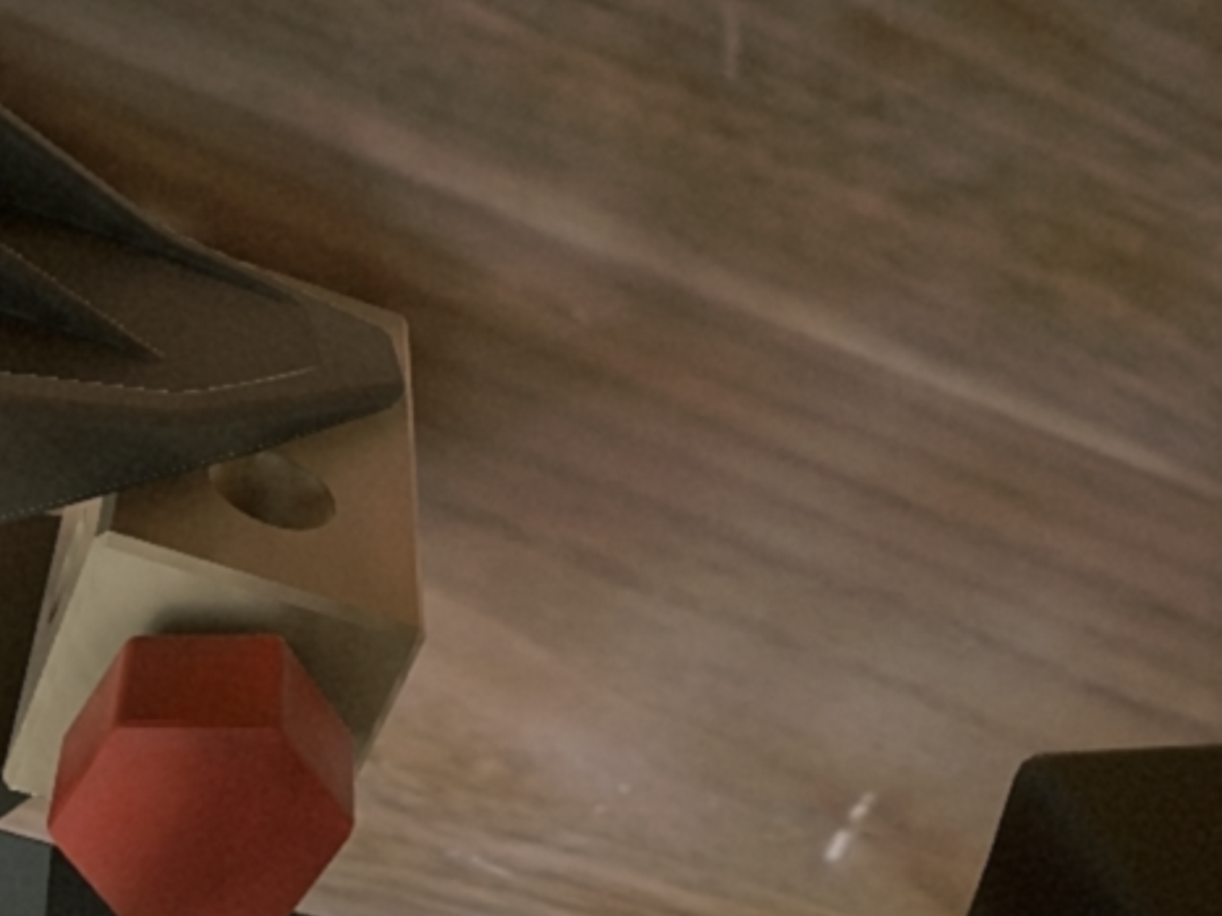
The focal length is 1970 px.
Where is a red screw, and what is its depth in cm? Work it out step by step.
Location: (171, 728)
Opposite edges: (54, 783), (352, 783)
Size in pixels = 352 - 54 = 298 px
Actual size ≈ 2.4 cm
Distance from the camera = focal length · actual size / size in pixels = 1970 · 2.4 / 298 = 15.9 cm
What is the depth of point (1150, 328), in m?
0.236
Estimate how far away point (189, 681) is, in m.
0.158
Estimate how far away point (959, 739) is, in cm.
26.7
